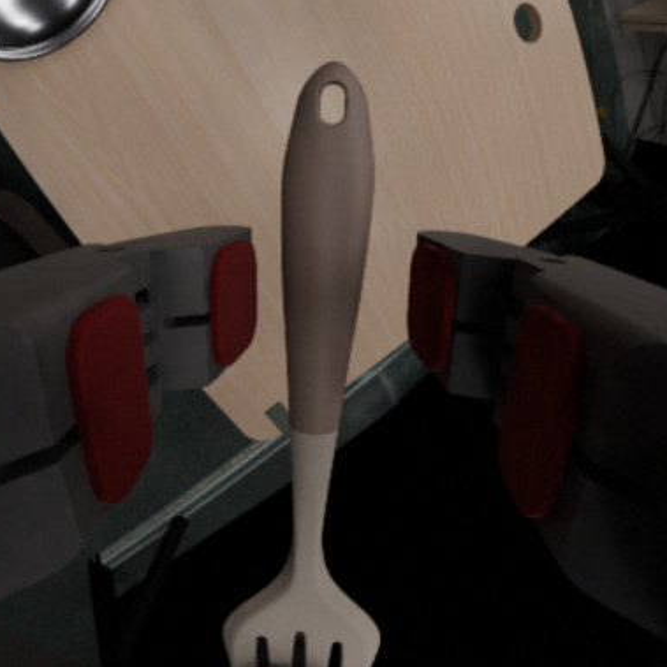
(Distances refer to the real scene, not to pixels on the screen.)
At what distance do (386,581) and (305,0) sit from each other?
1.260 meters

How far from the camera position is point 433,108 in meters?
0.429

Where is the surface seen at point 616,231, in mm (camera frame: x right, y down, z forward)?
(1174, -405, 1712)

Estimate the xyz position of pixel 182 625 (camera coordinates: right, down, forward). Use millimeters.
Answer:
(-466, 929, 1270)

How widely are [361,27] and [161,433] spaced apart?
1143mm

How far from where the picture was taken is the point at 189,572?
1.397 metres

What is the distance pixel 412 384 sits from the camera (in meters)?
1.572

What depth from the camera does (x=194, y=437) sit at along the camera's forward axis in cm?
128.7

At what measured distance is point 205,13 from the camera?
1.003ft

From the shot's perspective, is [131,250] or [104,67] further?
[104,67]

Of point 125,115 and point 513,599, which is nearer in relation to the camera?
point 125,115

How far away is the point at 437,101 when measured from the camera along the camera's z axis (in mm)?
427

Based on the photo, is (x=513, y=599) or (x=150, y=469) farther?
(x=150, y=469)

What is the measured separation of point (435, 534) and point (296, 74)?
1.161m

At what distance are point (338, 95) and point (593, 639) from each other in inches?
46.47

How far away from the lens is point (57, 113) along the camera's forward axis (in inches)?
11.50

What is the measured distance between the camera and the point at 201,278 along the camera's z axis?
10.4 centimetres
